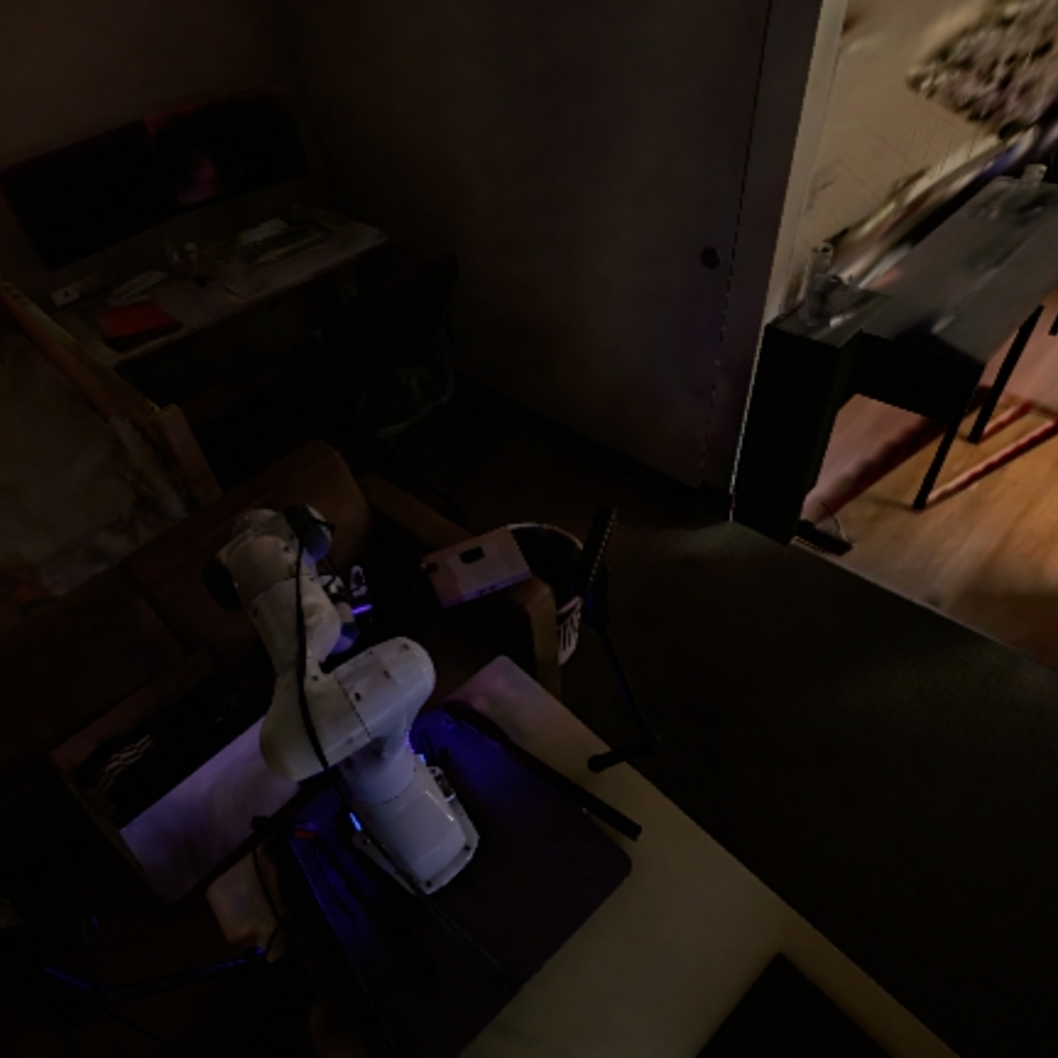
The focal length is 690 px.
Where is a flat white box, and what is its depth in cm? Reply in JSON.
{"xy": [491, 571], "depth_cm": 165.6}
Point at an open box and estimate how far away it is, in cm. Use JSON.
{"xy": [224, 782], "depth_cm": 140.9}
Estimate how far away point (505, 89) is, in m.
2.321
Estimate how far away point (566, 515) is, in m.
2.810
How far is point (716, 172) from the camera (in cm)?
196.9
